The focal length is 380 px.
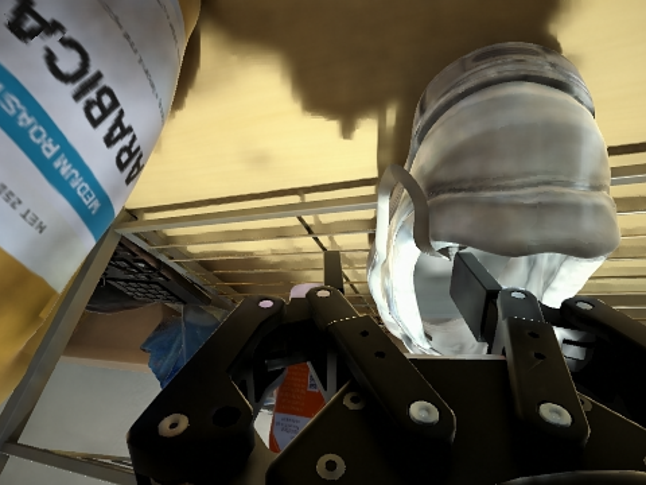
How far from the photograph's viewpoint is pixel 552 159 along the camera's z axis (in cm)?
12.9

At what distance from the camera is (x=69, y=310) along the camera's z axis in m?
0.347

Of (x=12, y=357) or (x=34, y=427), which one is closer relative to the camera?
(x=12, y=357)

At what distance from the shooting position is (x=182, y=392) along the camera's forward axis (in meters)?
0.083

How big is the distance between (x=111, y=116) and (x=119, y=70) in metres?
0.018

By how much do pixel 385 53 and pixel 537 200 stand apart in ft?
0.413

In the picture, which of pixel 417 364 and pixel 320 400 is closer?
pixel 417 364

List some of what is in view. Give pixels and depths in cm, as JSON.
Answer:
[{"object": "shoe rack", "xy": [3, 431], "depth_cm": 29.8}]

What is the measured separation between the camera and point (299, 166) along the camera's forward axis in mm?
299

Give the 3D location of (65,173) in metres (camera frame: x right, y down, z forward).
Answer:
(-0.095, -0.026, 0.145)

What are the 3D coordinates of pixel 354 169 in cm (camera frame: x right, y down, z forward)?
(2.4, -5.5, 29.0)

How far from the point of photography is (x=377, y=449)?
7.3 cm

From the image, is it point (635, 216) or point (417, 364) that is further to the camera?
point (635, 216)

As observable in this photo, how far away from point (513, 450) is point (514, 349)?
0.025 m

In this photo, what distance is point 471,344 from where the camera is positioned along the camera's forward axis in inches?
8.89

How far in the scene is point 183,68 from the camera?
0.783 ft

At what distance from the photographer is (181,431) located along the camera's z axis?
0.074m

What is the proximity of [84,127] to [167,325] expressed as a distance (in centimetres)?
63.4
